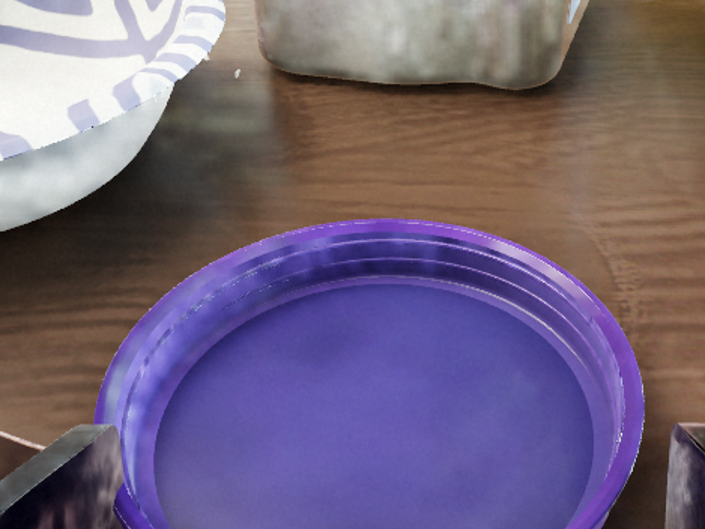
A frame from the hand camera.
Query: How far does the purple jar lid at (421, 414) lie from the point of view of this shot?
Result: around 15.5 centimeters
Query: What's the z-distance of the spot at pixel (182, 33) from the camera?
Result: around 21.8 centimeters
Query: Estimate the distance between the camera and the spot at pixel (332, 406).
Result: around 15.8 centimeters
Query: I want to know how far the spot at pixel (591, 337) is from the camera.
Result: around 15.7 centimeters
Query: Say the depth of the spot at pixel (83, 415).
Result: around 16.5 centimeters
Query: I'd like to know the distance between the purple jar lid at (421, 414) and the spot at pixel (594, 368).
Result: around 3.5 centimeters
